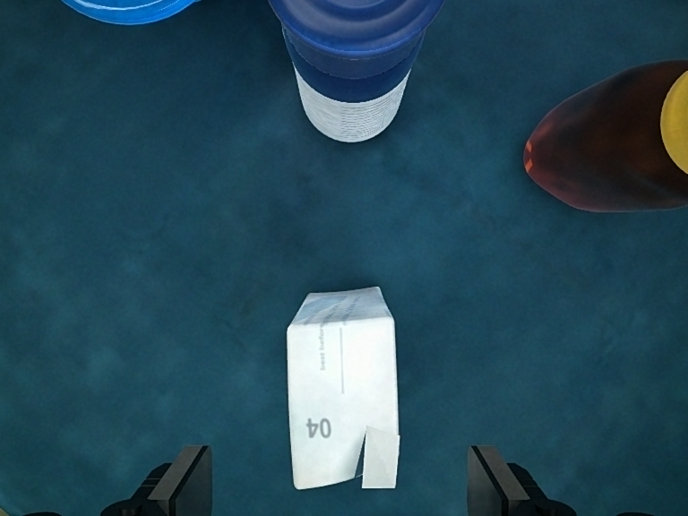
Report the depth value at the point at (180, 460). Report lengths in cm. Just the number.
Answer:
16.3
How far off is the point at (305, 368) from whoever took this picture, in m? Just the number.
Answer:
0.229
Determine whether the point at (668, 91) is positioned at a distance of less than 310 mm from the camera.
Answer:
yes
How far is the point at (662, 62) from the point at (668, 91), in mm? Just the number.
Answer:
21
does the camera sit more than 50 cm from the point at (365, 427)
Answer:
no
